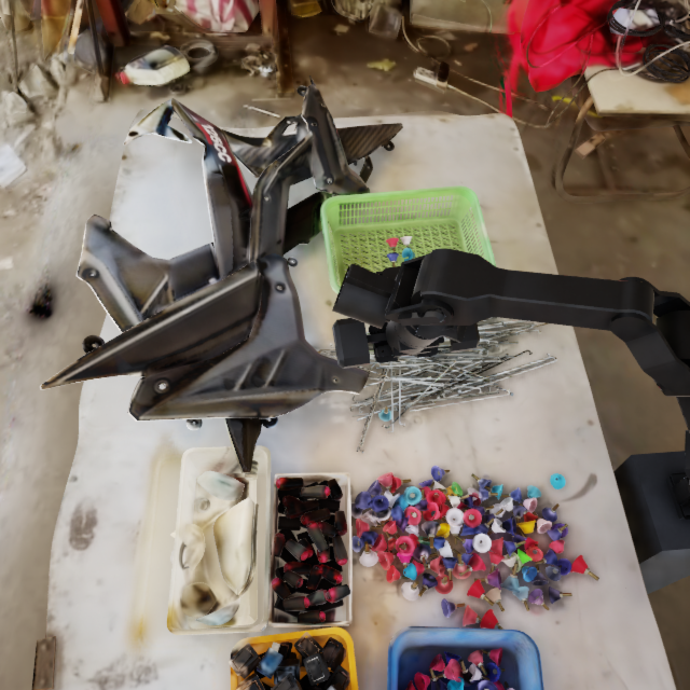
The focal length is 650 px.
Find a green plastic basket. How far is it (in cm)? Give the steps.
Location: (327, 211)
Edge pixels: (324, 247), (483, 218)
Apparent span = sqrt((483 - 324)^2 + (247 - 218)^2) = 162 px
True span: about 27.3 cm
Distance = focal length * true span / apparent span = 650 * 27.3 / 162 = 109.5 cm
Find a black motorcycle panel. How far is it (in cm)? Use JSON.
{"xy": [265, 363], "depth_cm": 89.7}
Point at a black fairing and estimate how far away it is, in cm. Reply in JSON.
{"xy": [254, 152], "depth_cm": 111.8}
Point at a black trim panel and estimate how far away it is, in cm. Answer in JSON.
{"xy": [184, 323], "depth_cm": 88.5}
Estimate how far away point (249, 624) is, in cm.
83.0
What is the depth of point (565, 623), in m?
0.835
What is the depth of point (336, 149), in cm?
112.4
